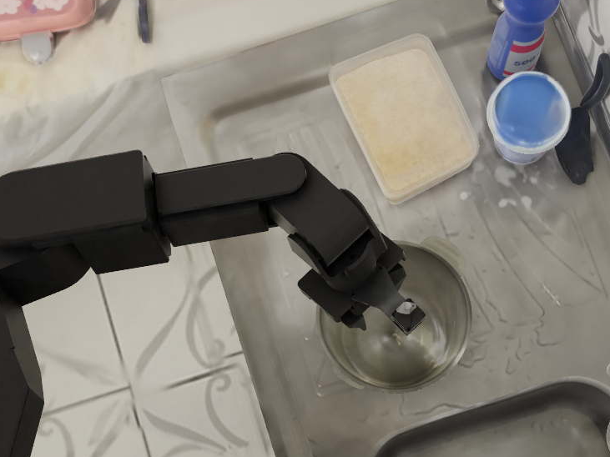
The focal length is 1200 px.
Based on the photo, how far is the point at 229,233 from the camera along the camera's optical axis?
3.964 ft

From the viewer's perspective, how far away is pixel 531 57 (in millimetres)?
1578

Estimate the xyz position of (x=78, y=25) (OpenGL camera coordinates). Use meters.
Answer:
(-0.358, 0.321, -1.906)

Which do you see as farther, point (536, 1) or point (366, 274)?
point (536, 1)

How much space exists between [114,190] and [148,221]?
0.045 meters

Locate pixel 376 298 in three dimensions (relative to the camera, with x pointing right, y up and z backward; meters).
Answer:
(0.073, -0.071, -1.210)

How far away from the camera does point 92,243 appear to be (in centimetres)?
115.8

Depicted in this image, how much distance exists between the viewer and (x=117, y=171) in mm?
1163

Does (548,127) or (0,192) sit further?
(548,127)

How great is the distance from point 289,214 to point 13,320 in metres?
0.288

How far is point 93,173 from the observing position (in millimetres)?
1166

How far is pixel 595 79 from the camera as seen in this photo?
152.0 centimetres

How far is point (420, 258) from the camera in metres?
1.470

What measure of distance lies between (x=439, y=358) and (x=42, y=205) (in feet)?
1.962

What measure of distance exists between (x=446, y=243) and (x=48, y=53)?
0.781 m

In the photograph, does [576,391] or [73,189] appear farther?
[576,391]

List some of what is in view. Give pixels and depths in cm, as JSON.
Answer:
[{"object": "blue detergent bottle", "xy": [510, 57], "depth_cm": 157.5}, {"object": "sink basin", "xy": [600, 397], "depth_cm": 154.4}]

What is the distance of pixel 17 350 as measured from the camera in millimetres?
1132
